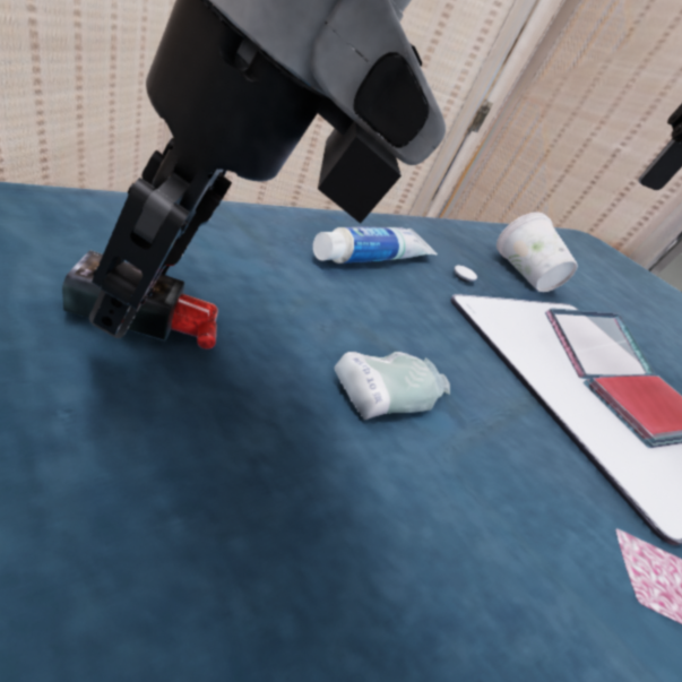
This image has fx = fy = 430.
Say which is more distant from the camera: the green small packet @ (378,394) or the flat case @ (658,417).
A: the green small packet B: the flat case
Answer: B
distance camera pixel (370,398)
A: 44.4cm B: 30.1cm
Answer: B
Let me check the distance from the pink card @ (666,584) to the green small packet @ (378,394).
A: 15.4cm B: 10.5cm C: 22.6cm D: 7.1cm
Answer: C
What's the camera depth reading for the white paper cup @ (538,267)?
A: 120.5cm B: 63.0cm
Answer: B
